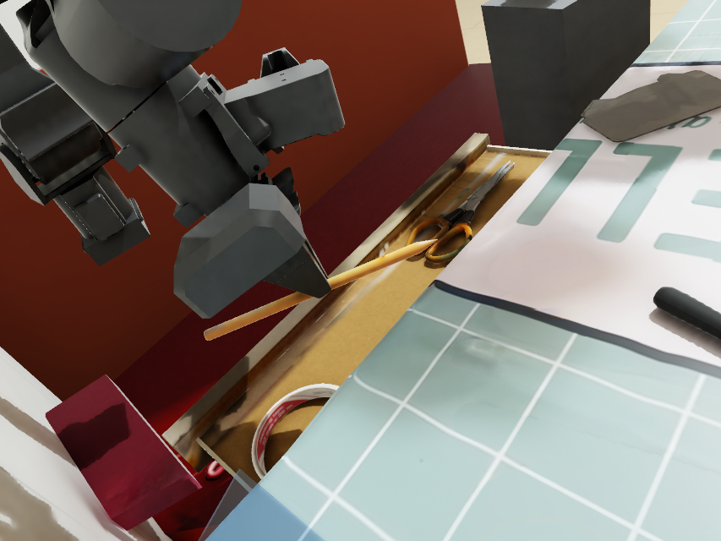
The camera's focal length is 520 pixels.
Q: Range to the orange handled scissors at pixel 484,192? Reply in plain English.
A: Looks like 538 millimeters.
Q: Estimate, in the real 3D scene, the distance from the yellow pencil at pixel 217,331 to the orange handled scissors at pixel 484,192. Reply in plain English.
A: Straight line: 317 millimeters.
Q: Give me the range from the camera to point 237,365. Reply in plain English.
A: It's roughly 449 millimeters from the lens.
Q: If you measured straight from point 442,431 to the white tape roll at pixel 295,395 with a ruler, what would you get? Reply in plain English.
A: About 174 millimeters, straight-line.
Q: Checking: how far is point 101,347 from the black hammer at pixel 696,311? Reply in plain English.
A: That's roughly 1046 millimeters.
